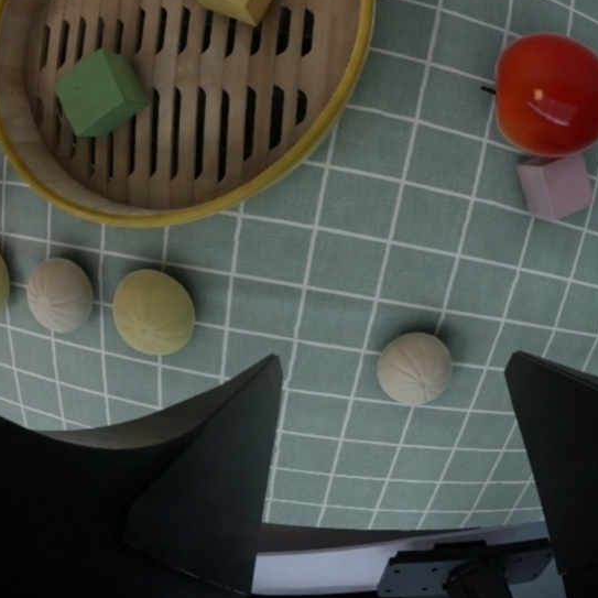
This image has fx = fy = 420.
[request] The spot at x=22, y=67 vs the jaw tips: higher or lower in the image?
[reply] Higher.
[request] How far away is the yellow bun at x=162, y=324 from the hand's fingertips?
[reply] 6 inches.
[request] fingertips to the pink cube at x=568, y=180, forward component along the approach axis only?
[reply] 5 inches.
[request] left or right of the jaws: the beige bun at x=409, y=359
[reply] Right.
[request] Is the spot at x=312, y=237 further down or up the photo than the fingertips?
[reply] Up.
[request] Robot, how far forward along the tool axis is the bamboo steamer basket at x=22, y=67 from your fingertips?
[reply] 6 inches.
